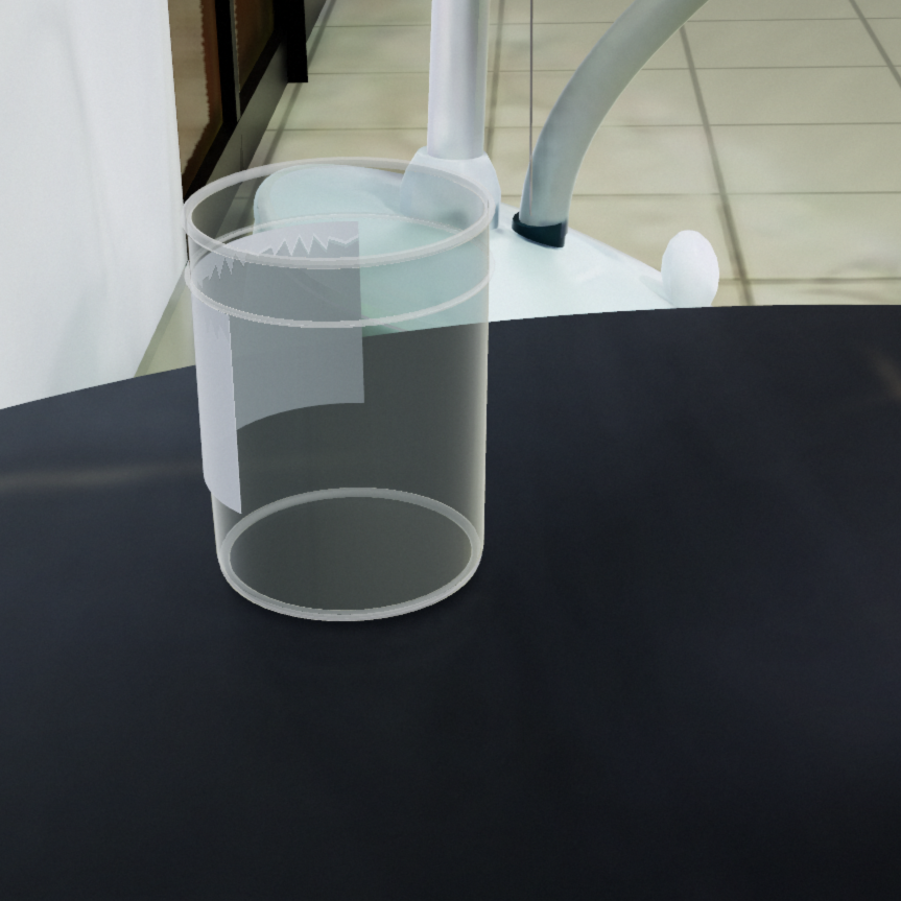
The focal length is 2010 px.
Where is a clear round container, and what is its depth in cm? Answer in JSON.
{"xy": [295, 379], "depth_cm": 30.3}
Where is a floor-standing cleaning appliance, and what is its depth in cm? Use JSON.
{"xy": [554, 265], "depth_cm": 93.2}
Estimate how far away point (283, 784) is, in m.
0.28
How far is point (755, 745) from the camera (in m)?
0.29
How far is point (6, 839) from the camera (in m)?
0.27
